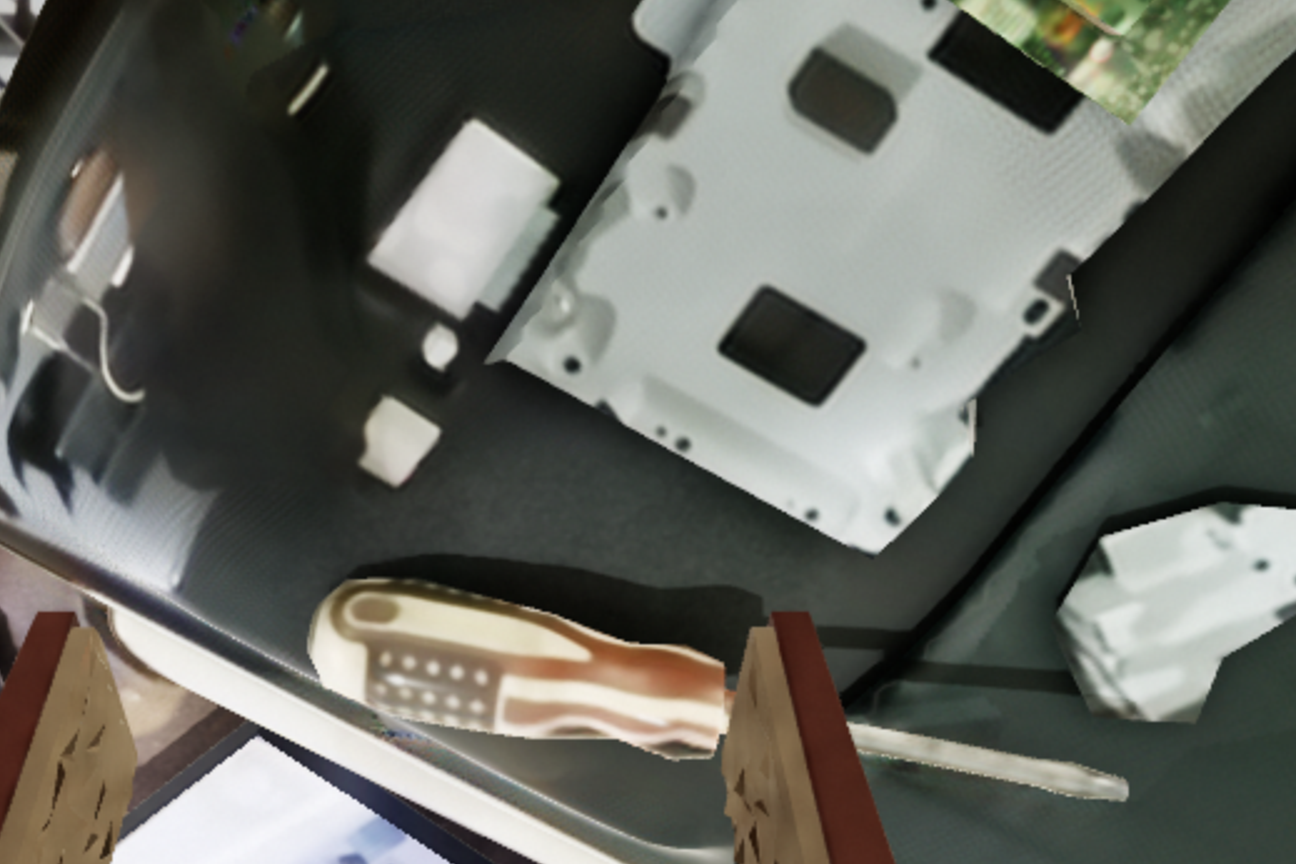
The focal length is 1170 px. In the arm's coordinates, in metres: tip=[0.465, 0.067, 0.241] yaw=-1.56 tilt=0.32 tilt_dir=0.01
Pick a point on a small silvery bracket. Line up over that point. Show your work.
Small silvery bracket: pixel (1252, 560)
Where the gripper would land: (461, 242)
Gap right in the image ≈ 0.195 m
Gap up in the image ≈ -0.077 m
Image right, in the arm's axes = (cos(yaw), sin(yaw)) = (cos(-1.56), sin(-1.56)) = (0.011, -1.000)
Image up, in the arm's axes = (-sin(yaw), cos(yaw)) = (1.000, 0.011)
Move = gap right · image right + gap up · image up = 0.195 · (0.011, -1.000) + (-0.077) · (1.000, 0.011) = (-0.075, -0.196) m
Goal = tip + move = (0.465, 0.067) + (-0.075, -0.196) = (0.390, -0.129) m
Distance to move = √((-0.075)² + (-0.196)²) = 0.210 m
Lined up to begin with (within 0.02 m)? 0.210 ≥ 0.02, so no
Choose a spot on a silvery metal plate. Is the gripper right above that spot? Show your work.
Silvery metal plate: pixel (895, 211)
Where the gripper would land: (461, 242)
Gap right in the image ≈ 0.097 m
Gap up in the image ≈ 0.011 m
Image right, in the arm's axes = (cos(yaw), sin(yaw)) = (cos(-1.56), sin(-1.56)) = (0.011, -1.000)
Image up, in the arm's axes = (-sin(yaw), cos(yaw)) = (1.000, 0.011)
Move = gap right · image right + gap up · image up = 0.097 · (0.011, -1.000) + 0.011 · (1.000, 0.011) = (0.012, -0.097) m
Goal = tip + move = (0.465, 0.067) + (0.012, -0.097) = (0.477, -0.030) m
Distance to move = √(0.012² + (-0.097)²) = 0.098 m
Lined up (within 0.02 m)? 0.098 ≥ 0.02, so no
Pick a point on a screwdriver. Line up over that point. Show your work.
Screwdriver: pixel (510, 682)
Where the gripper would land: (461, 242)
Gap right in the image ≈ 0.012 m
Gap up in the image ≈ -0.102 m
Image right, in the arm's axes = (cos(yaw), sin(yaw)) = (cos(-1.56), sin(-1.56)) = (0.011, -1.000)
Image up, in the arm's axes = (-sin(yaw), cos(yaw)) = (1.000, 0.011)
Move = gap right · image right + gap up · image up = 0.012 · (0.011, -1.000) + (-0.102) · (1.000, 0.011) = (-0.102, -0.013) m
Goal = tip + move = (0.465, 0.067) + (-0.102, -0.013) = (0.363, 0.054) m
Distance to move = √((-0.102)² + (-0.013)²) = 0.103 m
Lined up to begin with (within 0.02 m)? 0.103 ≥ 0.02, so no
